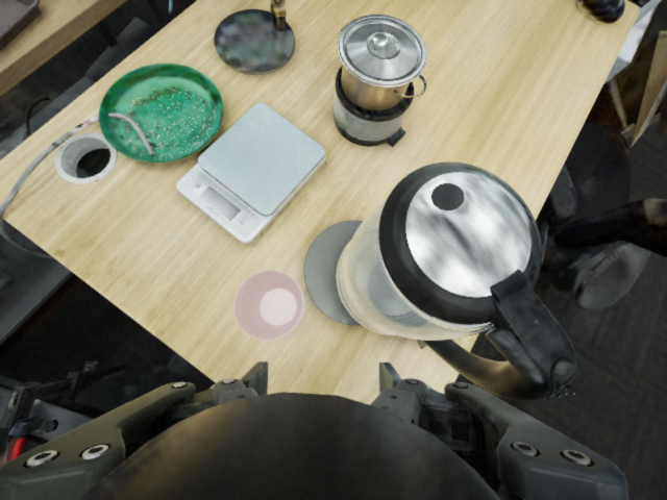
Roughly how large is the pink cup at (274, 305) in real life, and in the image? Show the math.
True span ≈ 7.8 cm
Opposite edges: (233, 305), (304, 305)
Apparent span = 304 - 233 = 71 px
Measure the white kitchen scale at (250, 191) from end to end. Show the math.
True span ≈ 20.1 cm
Opposite edges: (209, 217), (293, 125)
Apparent span = sqrt((293 - 209)^2 + (217 - 125)^2) = 125 px
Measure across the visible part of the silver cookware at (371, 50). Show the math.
True span ≈ 12.0 cm
Opposite edges: (338, 50), (426, 50)
Apparent span = 426 - 338 = 88 px
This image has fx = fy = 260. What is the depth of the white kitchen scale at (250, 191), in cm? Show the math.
Distance = focal length * true span / apparent span = 260 * 20.1 / 125 = 41.8 cm
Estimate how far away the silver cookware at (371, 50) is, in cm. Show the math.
Distance = focal length * true span / apparent span = 260 * 12.0 / 88 = 35.5 cm
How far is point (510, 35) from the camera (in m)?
0.56
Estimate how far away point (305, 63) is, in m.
0.50
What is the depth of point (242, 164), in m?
0.41
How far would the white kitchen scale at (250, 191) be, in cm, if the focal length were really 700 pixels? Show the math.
Distance = focal length * true span / apparent span = 700 * 20.1 / 125 = 112.6 cm
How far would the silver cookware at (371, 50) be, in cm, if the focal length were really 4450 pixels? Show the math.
Distance = focal length * true span / apparent span = 4450 * 12.0 / 88 = 606.8 cm
